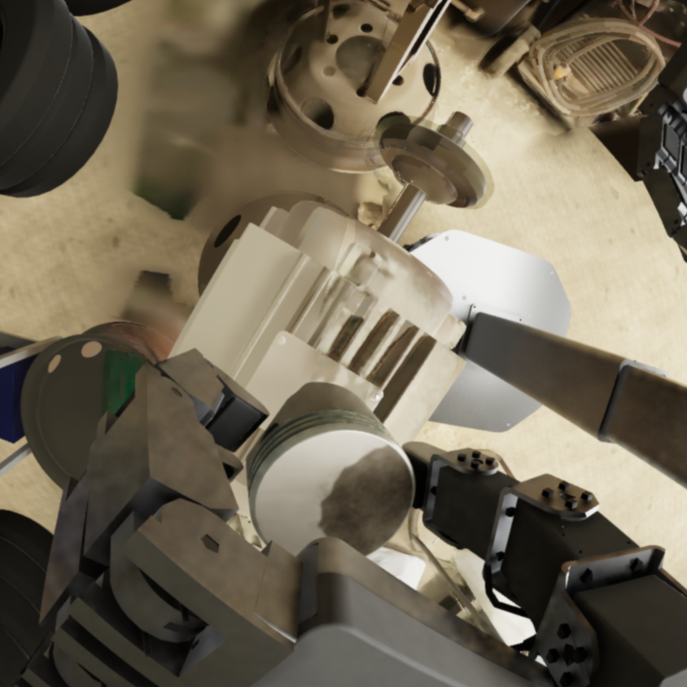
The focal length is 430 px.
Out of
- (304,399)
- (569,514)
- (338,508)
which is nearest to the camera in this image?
(569,514)

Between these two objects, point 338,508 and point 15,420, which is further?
point 15,420

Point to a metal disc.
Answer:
(465, 184)

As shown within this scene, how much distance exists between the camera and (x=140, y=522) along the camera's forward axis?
64 mm

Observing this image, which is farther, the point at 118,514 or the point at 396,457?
the point at 396,457

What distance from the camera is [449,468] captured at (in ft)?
0.539

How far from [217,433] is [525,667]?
0.448 ft

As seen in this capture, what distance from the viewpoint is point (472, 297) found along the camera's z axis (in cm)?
119.2

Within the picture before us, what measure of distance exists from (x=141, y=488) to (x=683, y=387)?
648mm

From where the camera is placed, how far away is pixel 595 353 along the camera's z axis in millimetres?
658

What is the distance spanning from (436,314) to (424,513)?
5.80 inches

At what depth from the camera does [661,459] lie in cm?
46.7

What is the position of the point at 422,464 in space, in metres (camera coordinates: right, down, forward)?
(0.034, 0.052, 0.177)

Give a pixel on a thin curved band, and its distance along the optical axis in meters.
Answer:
(467, 604), 1.221 meters

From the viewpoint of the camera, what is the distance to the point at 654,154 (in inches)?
8.96

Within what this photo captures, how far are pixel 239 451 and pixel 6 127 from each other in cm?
118.8

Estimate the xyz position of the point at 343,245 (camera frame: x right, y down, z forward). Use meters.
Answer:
(0.000, -0.060, 0.256)

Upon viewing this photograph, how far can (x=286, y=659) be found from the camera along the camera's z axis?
0.055 m

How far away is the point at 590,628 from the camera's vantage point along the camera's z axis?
2.84 inches

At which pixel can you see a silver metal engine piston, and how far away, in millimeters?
[338, 440], 154 millimeters
